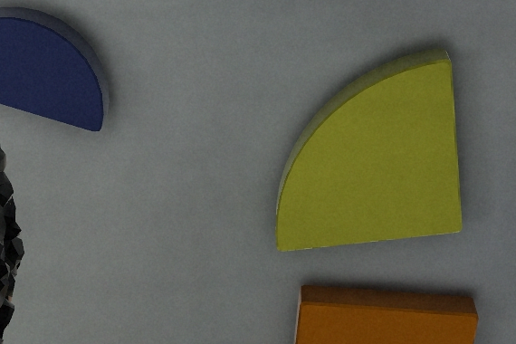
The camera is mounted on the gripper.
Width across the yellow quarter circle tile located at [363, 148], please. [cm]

2.2 centimetres

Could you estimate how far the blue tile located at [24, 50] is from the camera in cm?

12.5 centimetres

